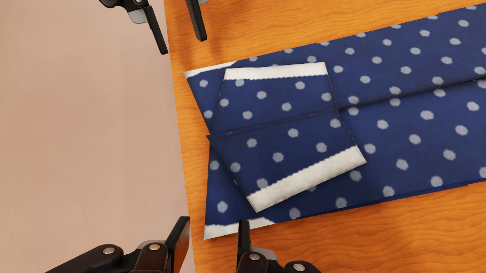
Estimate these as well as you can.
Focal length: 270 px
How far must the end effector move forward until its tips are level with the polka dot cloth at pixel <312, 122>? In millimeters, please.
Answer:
roughly 76 mm
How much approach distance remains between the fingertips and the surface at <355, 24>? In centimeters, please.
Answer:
roughly 14 cm
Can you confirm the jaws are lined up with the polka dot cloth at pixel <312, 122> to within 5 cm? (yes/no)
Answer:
no
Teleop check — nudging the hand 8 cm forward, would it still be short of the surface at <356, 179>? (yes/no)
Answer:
no
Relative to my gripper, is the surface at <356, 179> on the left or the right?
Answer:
right
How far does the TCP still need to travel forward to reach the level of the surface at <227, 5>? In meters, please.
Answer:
roughly 0.18 m
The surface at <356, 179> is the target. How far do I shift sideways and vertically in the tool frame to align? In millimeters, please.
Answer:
right by 106 mm, up by 21 mm
